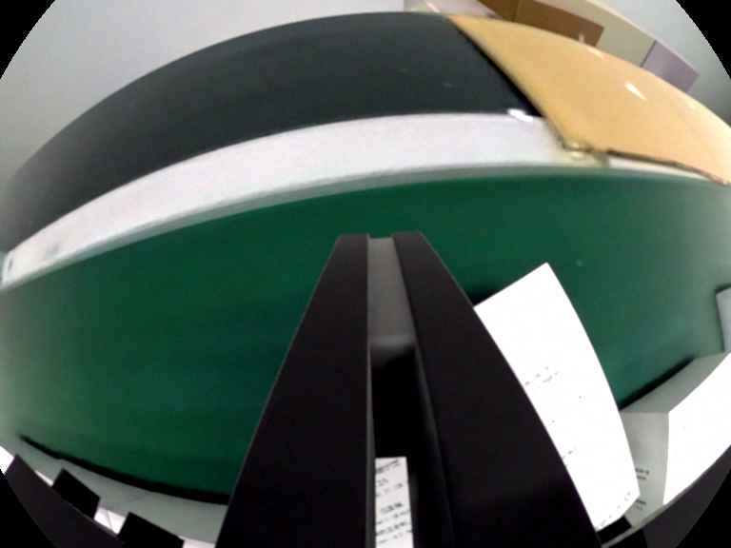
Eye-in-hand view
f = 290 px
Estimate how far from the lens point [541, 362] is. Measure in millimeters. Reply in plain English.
Relative to the camera, point [541, 362] sits at a depth of 88 mm.

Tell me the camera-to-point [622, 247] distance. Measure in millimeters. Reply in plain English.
Point [622, 247] lies at roughly 149 mm from the camera.

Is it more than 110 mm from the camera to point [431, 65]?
yes

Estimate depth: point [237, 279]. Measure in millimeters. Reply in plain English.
From the lens, point [237, 279] is about 149 mm away.

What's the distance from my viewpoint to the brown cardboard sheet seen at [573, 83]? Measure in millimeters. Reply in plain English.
The brown cardboard sheet seen at [573, 83] lies at roughly 205 mm from the camera.

